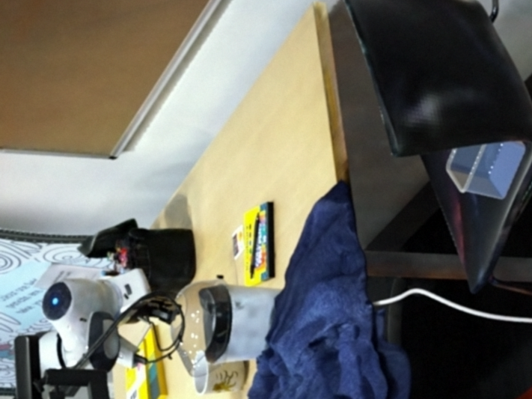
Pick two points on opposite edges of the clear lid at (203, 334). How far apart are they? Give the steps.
Physical span ≈ 18.0 cm
Endpoints: (202, 280), (205, 375)
Apparent span = √((205 − 202)² + (375 − 280)²) = 95 px
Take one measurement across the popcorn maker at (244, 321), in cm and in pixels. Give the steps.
Physical span ≈ 14.8 cm
Endpoints: (235, 360), (253, 286)
Apparent span = √((253 − 235)² + (360 − 286)²) = 76 px
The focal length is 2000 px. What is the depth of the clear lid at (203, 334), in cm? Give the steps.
Distance from the camera = focal length × physical span ÷ apparent span = 2000 × 18.0 ÷ 95 = 378.9 cm
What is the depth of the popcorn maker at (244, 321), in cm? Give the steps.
Distance from the camera = focal length × physical span ÷ apparent span = 2000 × 14.8 ÷ 76 = 389.5 cm
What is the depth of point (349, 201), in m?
3.814
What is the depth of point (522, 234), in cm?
473.6
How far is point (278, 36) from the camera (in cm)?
423.4
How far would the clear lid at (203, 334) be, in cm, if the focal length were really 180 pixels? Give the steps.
Distance from the camera = focal length × physical span ÷ apparent span = 180 × 18.0 ÷ 95 = 34.1 cm
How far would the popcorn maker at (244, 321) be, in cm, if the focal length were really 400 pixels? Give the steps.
Distance from the camera = focal length × physical span ÷ apparent span = 400 × 14.8 ÷ 76 = 77.9 cm
